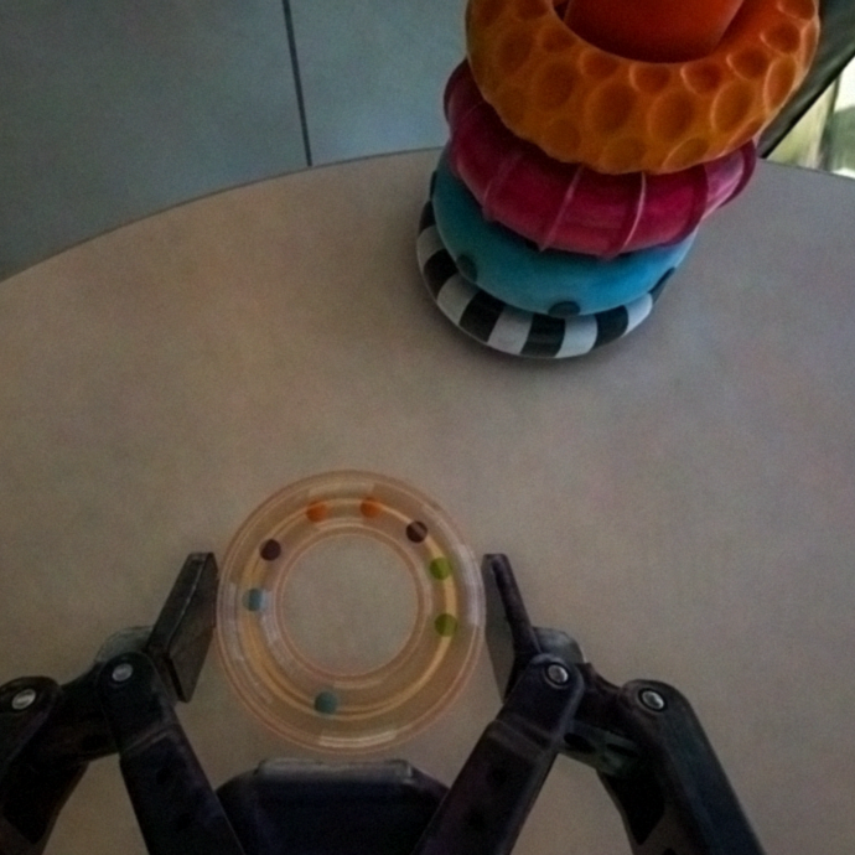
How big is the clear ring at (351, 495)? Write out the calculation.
Physical size ≈ 8.0 cm
Opposite edges: (348, 469), (348, 754)
Apparent size = 754 − 469 = 285 px
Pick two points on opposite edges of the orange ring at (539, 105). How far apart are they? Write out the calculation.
Physical size ≈ 7.5 cm
Opposite edges: (478, 87), (799, 87)
Apparent size = 799 − 478 = 321 px
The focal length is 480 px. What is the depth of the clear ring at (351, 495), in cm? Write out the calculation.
Distance from the camera = focal length × physical size ÷ apparent size = 480 × 8.0 ÷ 285 = 13.5 cm
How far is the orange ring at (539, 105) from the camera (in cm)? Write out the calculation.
Distance from the camera = focal length × physical size ÷ apparent size = 480 × 7.5 ÷ 321 = 11.2 cm
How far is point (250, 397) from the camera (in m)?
0.20
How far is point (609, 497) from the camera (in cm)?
18.9
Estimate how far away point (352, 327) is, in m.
0.21
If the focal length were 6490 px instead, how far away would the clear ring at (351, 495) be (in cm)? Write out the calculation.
Distance from the camera = focal length × physical size ÷ apparent size = 6490 × 8.0 ÷ 285 = 182.2 cm
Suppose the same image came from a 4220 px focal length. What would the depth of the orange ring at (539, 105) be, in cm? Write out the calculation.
Distance from the camera = focal length × physical size ÷ apparent size = 4220 × 7.5 ÷ 321 = 98.6 cm
